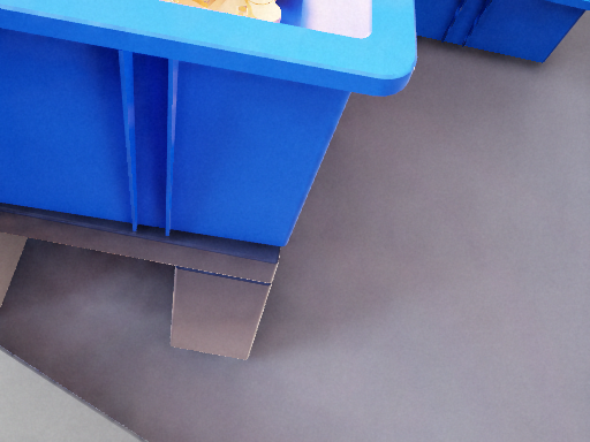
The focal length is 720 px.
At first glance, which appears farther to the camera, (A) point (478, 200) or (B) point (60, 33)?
(A) point (478, 200)

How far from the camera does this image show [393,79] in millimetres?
358

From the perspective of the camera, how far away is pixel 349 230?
0.832 meters

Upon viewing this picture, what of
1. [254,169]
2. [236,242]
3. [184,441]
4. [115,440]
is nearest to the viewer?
[115,440]

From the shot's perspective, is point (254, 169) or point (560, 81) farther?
point (560, 81)

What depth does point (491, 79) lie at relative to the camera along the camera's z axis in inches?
39.77

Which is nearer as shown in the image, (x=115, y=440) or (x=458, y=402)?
(x=115, y=440)

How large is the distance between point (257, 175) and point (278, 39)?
13.6cm

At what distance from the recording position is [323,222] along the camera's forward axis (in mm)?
832

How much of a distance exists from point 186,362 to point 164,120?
1.136 feet

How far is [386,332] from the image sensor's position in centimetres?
77.1

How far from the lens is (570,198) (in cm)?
91.8

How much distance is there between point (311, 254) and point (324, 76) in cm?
46.2

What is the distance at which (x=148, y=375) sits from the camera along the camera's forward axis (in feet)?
2.297

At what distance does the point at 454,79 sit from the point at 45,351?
2.104 ft

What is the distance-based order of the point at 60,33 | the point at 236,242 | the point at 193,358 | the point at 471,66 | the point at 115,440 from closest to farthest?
the point at 60,33
the point at 115,440
the point at 236,242
the point at 193,358
the point at 471,66

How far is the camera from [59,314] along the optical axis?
0.718m

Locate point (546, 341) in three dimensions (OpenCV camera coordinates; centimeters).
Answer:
(28.1, 13.4, 79.9)

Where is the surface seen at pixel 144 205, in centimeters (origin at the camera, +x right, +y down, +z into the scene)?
(-11.0, -1.1, 52.2)

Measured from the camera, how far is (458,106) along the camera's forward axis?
97.1cm

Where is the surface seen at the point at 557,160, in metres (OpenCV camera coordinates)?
(0.347, -0.080, 0.949)

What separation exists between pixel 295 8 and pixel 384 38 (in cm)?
35.7

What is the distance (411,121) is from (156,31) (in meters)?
0.638
